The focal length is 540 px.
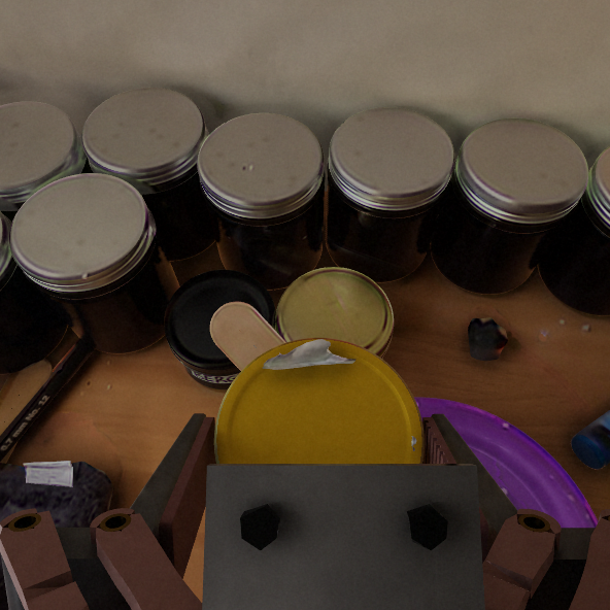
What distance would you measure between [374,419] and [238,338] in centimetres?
11.1

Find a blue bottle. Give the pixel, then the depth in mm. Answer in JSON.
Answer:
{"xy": [596, 449], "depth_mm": 302}

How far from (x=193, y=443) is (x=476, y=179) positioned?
0.231 metres

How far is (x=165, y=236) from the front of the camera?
0.363m

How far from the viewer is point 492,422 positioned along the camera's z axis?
0.268 meters

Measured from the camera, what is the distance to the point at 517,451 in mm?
265

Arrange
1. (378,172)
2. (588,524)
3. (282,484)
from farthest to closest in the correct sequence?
1. (378,172)
2. (588,524)
3. (282,484)

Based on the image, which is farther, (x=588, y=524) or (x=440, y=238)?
(x=440, y=238)

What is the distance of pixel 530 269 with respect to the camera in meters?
0.357

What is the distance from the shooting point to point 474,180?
1.020 feet

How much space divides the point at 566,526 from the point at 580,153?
0.677 ft

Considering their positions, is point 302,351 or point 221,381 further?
point 221,381

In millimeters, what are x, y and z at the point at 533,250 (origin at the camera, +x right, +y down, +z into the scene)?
(139, -33, 331)

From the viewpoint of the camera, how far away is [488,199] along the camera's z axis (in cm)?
30.5

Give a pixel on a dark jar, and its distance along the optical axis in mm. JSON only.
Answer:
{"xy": [481, 253], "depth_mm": 337}

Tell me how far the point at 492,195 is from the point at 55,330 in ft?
0.918

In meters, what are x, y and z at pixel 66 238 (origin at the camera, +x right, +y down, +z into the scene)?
(-0.127, -0.035, 0.290)

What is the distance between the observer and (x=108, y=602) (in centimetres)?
10.9

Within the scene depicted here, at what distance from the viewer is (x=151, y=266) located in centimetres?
30.9
